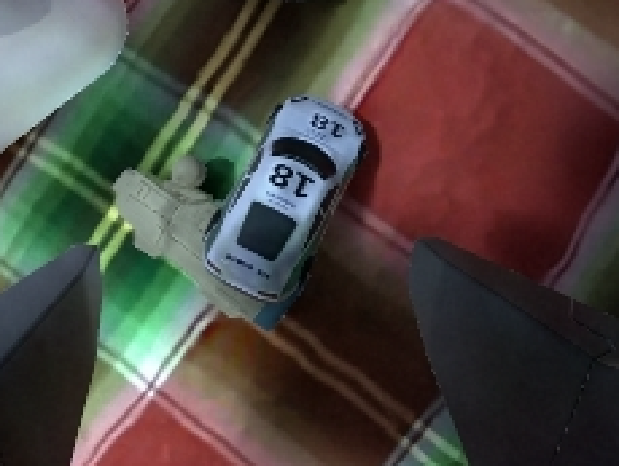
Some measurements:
lens-to-point at (308, 171) distance: 15 centimeters
the point at (431, 324) distance from viewpoint: 11 centimeters
depth to the point at (321, 222): 16 centimeters
the point at (20, 55) or the point at (33, 418) farther away: the point at (20, 55)
distance from camera to the point at (531, 461): 8 centimeters
distance between the point at (563, 424) and the point at (33, 418): 6 centimeters
the point at (563, 424) range from camera: 7 centimeters
